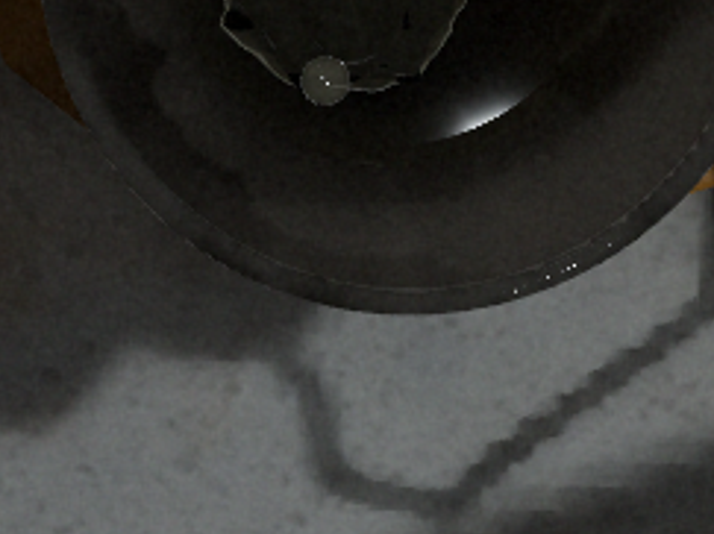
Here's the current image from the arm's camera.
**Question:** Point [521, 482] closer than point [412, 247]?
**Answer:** nope

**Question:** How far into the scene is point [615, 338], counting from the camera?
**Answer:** It's roughly 26.3 cm from the lens.

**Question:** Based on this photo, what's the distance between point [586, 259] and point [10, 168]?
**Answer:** Roughly 14.4 cm in a straight line.

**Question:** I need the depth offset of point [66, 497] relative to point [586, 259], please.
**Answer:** Roughly 12.3 cm farther from the camera.

